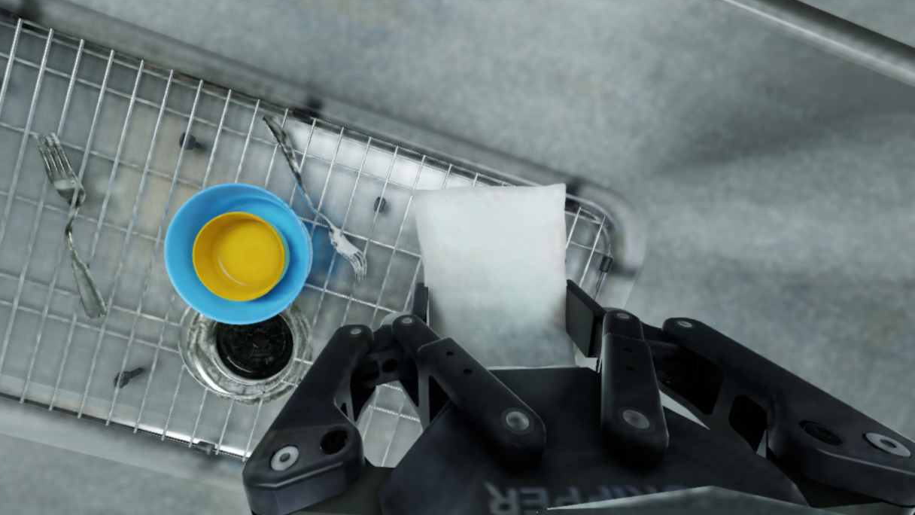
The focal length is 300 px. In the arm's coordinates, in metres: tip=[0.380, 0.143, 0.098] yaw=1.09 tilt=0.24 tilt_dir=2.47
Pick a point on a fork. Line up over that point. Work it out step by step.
Fork: pixel (78, 271)
Where the gripper would land: (456, 262)
Offset right in the image: about -0.354 m
Offset up in the image: about 0.006 m (measured parallel to the ground, though from here the point appears below the landing spot)
Image right, in the arm's axes = (cos(yaw), sin(yaw)) = (cos(1.09), sin(1.09)) = (0.462, 0.887)
Image up, in the arm's axes = (-sin(yaw), cos(yaw)) = (-0.887, 0.462)
Move = offset right * image right + offset up * image up = -0.354 * (0.462, 0.887) + 0.006 * (-0.887, 0.462) = (-0.169, -0.311) m
New position = tip + move = (0.380, 0.143) + (-0.169, -0.311) = (0.211, -0.168) m
Distance to move = sqrt((-0.169)^2 + (-0.311)^2) = 0.354 m
Lined up to begin with (within 0.02 m)? 0.354 >= 0.02, so no
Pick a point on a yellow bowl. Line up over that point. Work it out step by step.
Yellow bowl: pixel (248, 263)
Where the gripper would land: (456, 262)
Offset right in the image: about -0.201 m
Offset up in the image: about 0.008 m
Image right, in the arm's axes = (cos(yaw), sin(yaw)) = (cos(1.09), sin(1.09)) = (0.462, 0.887)
Image up, in the arm's axes = (-sin(yaw), cos(yaw)) = (-0.887, 0.462)
Move = offset right * image right + offset up * image up = -0.201 * (0.462, 0.887) + 0.008 * (-0.887, 0.462) = (-0.100, -0.175) m
New position = tip + move = (0.380, 0.143) + (-0.100, -0.175) = (0.280, -0.032) m
Distance to move = sqrt((-0.100)^2 + (-0.175)^2) = 0.202 m
Lined up to begin with (within 0.02 m)? 0.202 >= 0.02, so no
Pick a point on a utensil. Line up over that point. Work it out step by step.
Utensil: pixel (335, 239)
Where the gripper would land: (456, 262)
Offset right in the image: about -0.118 m
Offset up in the image: about 0.029 m
Image right, in the arm's axes = (cos(yaw), sin(yaw)) = (cos(1.09), sin(1.09)) = (0.462, 0.887)
Image up, in the arm's axes = (-sin(yaw), cos(yaw)) = (-0.887, 0.462)
Move = offset right * image right + offset up * image up = -0.118 * (0.462, 0.887) + 0.029 * (-0.887, 0.462) = (-0.080, -0.091) m
New position = tip + move = (0.380, 0.143) + (-0.080, -0.091) = (0.300, 0.052) m
Distance to move = sqrt((-0.080)^2 + (-0.091)^2) = 0.121 m
Lined up to begin with (within 0.02 m)? 0.121 >= 0.02, so no
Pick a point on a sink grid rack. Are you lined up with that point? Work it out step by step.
Sink grid rack: pixel (123, 378)
Where the gripper would land: (456, 262)
Offset right in the image: about -0.331 m
Offset up in the image: about -0.101 m
Image right, in the arm's axes = (cos(yaw), sin(yaw)) = (cos(1.09), sin(1.09)) = (0.462, 0.887)
Image up, in the arm's axes = (-sin(yaw), cos(yaw)) = (-0.887, 0.462)
Move = offset right * image right + offset up * image up = -0.331 * (0.462, 0.887) + (-0.101) * (-0.887, 0.462) = (-0.063, -0.340) m
New position = tip + move = (0.380, 0.143) + (-0.063, -0.340) = (0.317, -0.197) m
Distance to move = sqrt((-0.063)^2 + (-0.340)^2) = 0.346 m
Lined up (within 0.02 m)? 0.346 >= 0.02, so no
